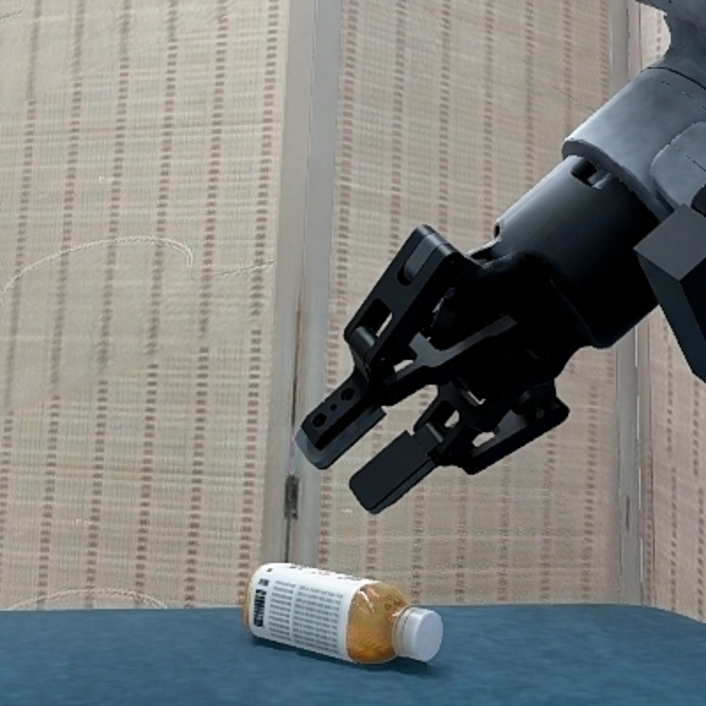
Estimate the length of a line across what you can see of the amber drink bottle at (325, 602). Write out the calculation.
True span ≈ 6.4 cm
Edge pixels: (314, 650), (333, 571)
Span in the image = √((333 - 314)² + (650 - 571)²) = 81 px
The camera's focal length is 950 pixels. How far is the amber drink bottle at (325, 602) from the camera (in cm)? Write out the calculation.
Distance = focal length · true span / span in the image = 950 · 6.4 / 81 = 75.1 cm
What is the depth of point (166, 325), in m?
1.121
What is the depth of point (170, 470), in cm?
109.6
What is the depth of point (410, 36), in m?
1.194
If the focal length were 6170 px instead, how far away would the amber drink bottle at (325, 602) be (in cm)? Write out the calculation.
Distance = focal length · true span / span in the image = 6170 · 6.4 / 81 = 487.5 cm
